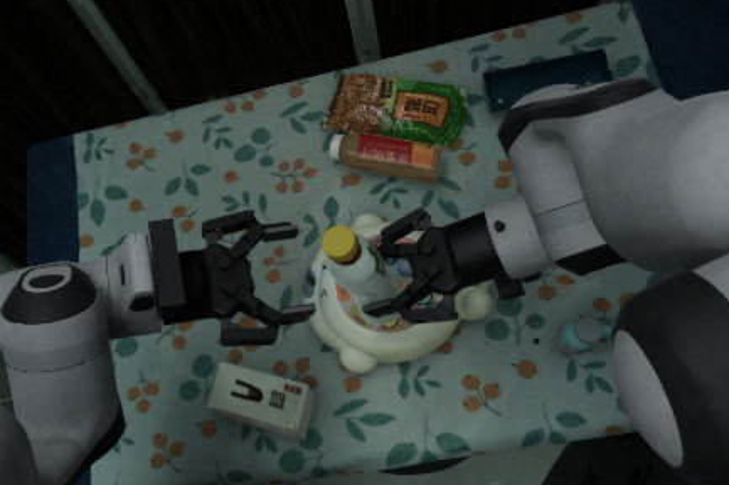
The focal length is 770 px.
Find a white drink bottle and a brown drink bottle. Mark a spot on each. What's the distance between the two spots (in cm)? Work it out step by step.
White drink bottle: pixel (379, 287), depth ≈ 85.7 cm
Brown drink bottle: pixel (379, 152), depth ≈ 112.2 cm
Offset across the image ≈ 18.2 cm
Depth offset = 112.2 - 85.7 = 26.5 cm
Straight-line distance = sqrt(offset across the image^2 + depth offset^2) = sqrt(18.2^2 + 26.5^2) = 32.1 cm
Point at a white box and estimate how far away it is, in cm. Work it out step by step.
Pixel: (251, 398)
Edge pixels: (213, 387), (311, 414)
Apparent size = sqrt((311 - 213)^2 + (414 - 387)^2) = 102 px
True size ≈ 13.6 cm
Distance = focal length * true size / apparent size = 770 * 13.6 / 102 = 102.7 cm
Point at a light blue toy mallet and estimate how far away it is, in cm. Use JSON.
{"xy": [578, 337], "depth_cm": 93.6}
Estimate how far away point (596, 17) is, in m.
1.166
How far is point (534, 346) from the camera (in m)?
1.014
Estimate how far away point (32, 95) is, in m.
1.531
